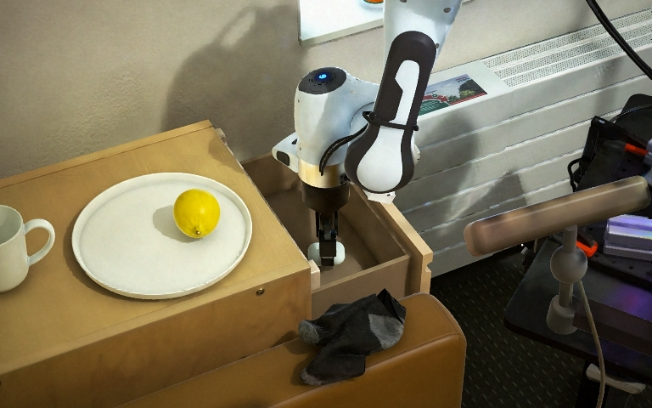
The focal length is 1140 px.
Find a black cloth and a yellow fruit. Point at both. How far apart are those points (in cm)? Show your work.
Black cloth: pixel (353, 338), depth ≈ 153.6 cm
Yellow fruit: pixel (194, 214), depth ≈ 164.8 cm
Offset in the image plane ≈ 28.1 cm
Depth offset = 164.8 - 153.6 = 11.2 cm
Total distance = √(offset in the image plane² + depth offset²) = √(28.1² + 11.2²) = 30.2 cm
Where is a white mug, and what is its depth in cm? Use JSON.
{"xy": [8, 261], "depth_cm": 156.9}
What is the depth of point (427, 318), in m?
1.620
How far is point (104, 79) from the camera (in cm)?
189.6
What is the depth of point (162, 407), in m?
1.511
